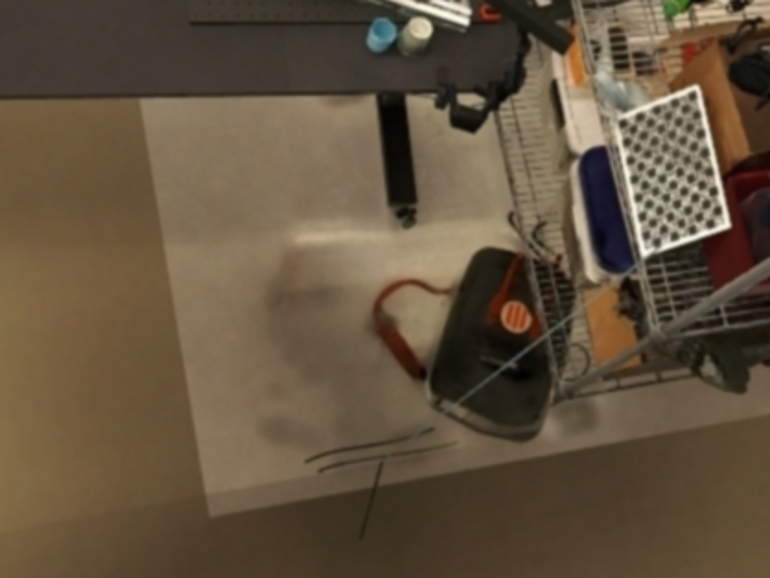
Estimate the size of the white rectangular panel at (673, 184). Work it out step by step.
Real span ≈ 29.6 cm
Endpoints: (655, 101), (687, 242)
Span in pixels = √((687 - 655)² + (242 - 101)²) = 145 px
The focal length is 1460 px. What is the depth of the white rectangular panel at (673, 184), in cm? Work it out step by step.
Distance from the camera = focal length × real span / span in pixels = 1460 × 29.6 / 145 = 298.0 cm
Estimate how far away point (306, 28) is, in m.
2.805
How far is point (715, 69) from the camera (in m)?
2.868
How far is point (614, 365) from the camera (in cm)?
311.8
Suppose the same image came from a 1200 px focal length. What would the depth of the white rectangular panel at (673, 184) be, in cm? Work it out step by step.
Distance from the camera = focal length × real span / span in pixels = 1200 × 29.6 / 145 = 245.0 cm
